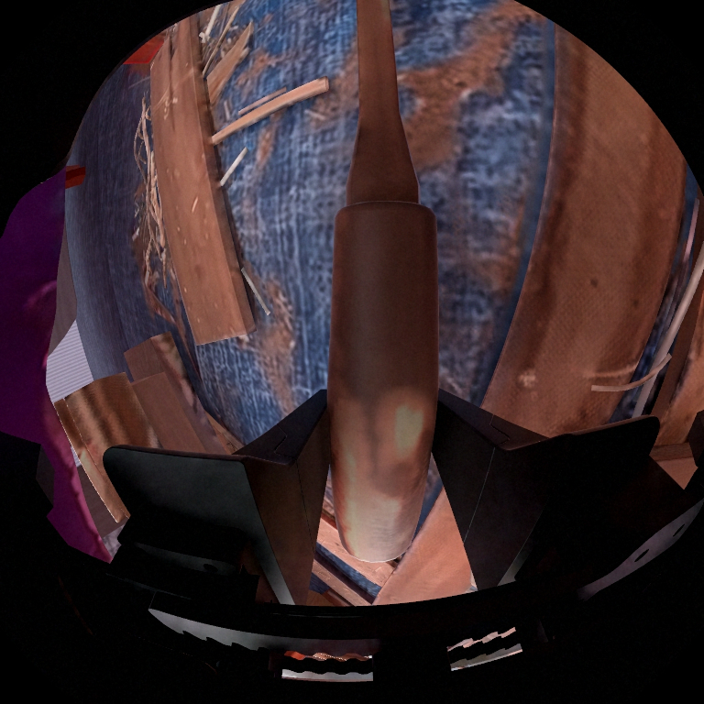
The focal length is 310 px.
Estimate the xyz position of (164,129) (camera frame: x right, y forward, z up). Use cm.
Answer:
(-14.5, 16.3, 17.2)

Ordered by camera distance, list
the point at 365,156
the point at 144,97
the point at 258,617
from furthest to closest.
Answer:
the point at 144,97, the point at 365,156, the point at 258,617

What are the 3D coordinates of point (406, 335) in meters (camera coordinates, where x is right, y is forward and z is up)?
(0.013, 0.071, 0.004)

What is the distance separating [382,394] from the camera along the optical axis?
0.243 ft

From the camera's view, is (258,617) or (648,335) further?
(648,335)

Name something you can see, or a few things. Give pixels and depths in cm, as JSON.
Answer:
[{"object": "chisel", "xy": [370, 431], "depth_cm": 7.7}, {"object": "split wood stick", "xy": [282, 103], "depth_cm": 11.6}, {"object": "flat wood scrap", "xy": [237, 52], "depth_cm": 11.7}]

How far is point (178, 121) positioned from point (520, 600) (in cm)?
27.4

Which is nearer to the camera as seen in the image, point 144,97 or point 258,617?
point 258,617

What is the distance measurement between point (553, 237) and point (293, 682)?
0.371 ft

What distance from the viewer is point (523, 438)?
0.062m

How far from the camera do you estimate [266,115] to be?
0.406 feet

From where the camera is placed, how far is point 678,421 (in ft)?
0.215

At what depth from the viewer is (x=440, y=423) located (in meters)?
0.090

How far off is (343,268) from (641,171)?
10.2 centimetres

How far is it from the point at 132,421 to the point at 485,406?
207mm

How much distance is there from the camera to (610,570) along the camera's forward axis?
0.024m

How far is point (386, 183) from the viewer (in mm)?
67

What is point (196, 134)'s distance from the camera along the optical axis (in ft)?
0.475
